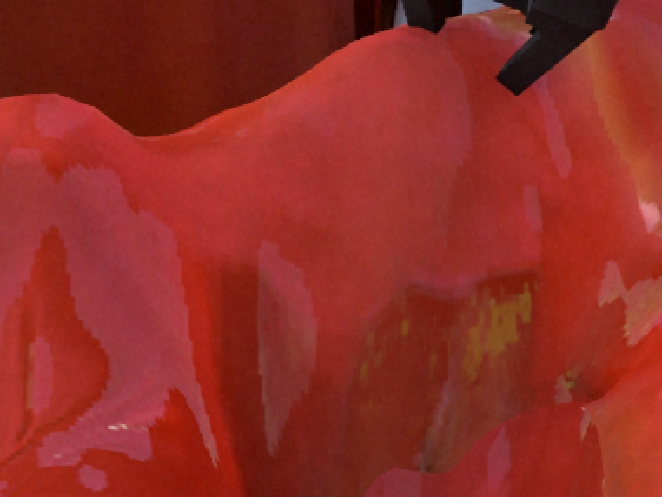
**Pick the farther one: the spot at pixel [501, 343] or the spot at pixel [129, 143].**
spot at pixel [501, 343]

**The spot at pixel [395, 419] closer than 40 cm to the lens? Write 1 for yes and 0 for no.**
1

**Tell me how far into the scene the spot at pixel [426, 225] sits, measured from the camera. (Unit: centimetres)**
29.8

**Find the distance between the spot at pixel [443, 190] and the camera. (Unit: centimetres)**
29.7

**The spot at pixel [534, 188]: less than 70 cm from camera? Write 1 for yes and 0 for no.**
1

